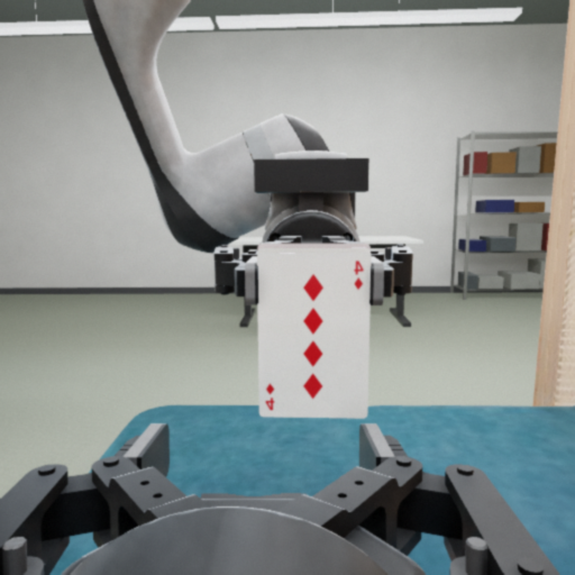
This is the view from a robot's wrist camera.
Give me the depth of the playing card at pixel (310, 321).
~23.8 cm
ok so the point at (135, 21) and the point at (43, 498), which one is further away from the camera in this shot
the point at (135, 21)
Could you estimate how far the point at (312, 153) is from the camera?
~39.2 cm
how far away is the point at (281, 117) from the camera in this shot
~45.6 cm
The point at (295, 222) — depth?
~35.0 cm
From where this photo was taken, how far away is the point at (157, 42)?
~38.4 cm
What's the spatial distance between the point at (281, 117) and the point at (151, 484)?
~39.6 cm
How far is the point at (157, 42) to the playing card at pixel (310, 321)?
~28.9 cm
